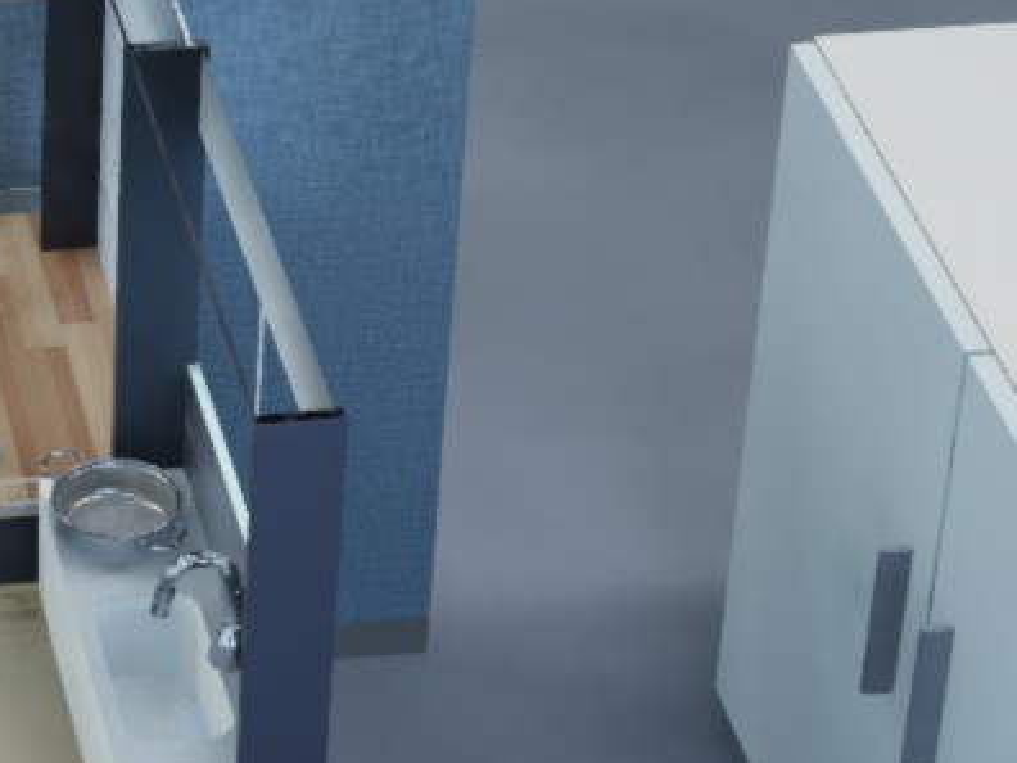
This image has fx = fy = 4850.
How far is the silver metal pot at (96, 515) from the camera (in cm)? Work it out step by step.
Physical size ~ 9.6 cm
Edge pixels: (51, 506), (182, 506)
Size in pixels = 182 - 51 = 131 px
Distance = focal length * physical size / size in pixels = 4850 * 9.6 / 131 = 355.4 cm
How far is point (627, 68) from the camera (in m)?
5.159
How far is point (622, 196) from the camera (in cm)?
494.5
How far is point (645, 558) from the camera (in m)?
4.427
